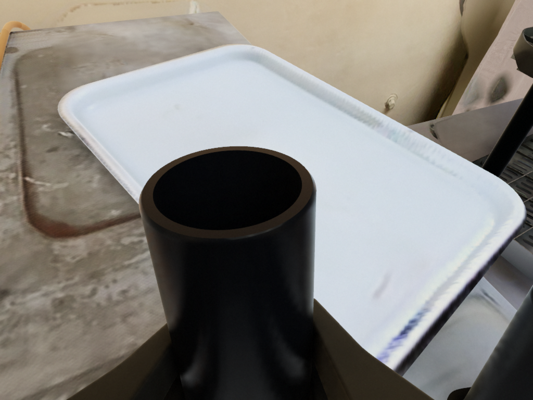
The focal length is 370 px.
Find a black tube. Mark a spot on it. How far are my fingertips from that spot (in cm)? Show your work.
Where the fingertips would meet: at (249, 320), depth ≈ 10.8 cm
Black tube: at (247, 342), depth ≈ 6.5 cm
Forward = object depth - fingertip depth = 6.5 - 10.8 = -4.3 cm
Right of the fingertips ≈ 0.2 cm
Down from the fingertips ≈ -1.0 cm
Distance = √(forward² + right² + down²) = √((-4.3)² + 0.2² + (-1.0)²) = 4.4 cm
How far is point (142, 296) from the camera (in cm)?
22.7
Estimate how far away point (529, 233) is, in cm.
63.0
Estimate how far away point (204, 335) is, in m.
0.065
